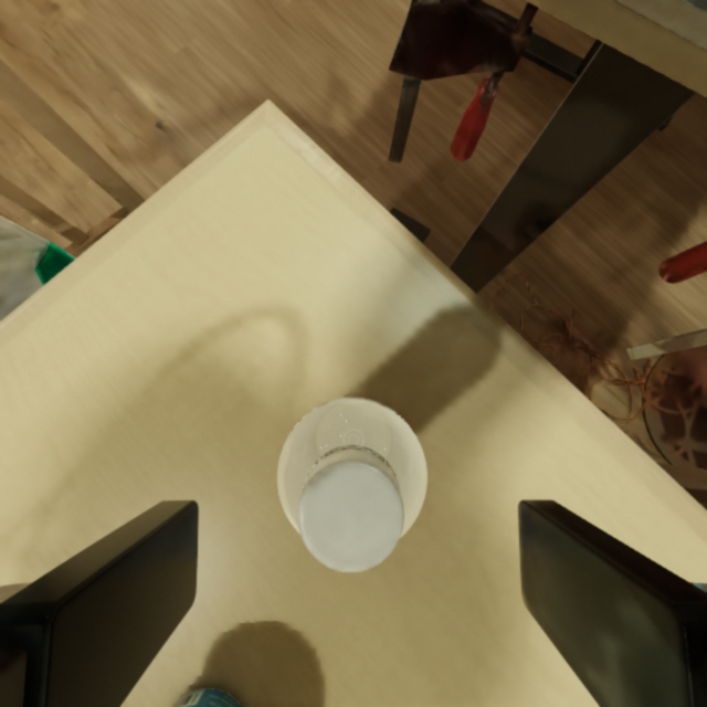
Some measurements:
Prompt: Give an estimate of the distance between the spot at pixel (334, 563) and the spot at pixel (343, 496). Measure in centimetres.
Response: Just about 1.7 cm.

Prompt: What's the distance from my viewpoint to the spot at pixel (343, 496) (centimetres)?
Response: Depth: 9.4 cm.

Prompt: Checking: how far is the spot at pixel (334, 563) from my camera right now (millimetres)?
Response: It's 92 mm away.

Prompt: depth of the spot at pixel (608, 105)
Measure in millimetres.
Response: Roughly 340 mm from the viewpoint.

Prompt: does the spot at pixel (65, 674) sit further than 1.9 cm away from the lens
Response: yes

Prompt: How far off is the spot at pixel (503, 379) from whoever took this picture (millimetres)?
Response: It's roughly 307 mm from the lens.

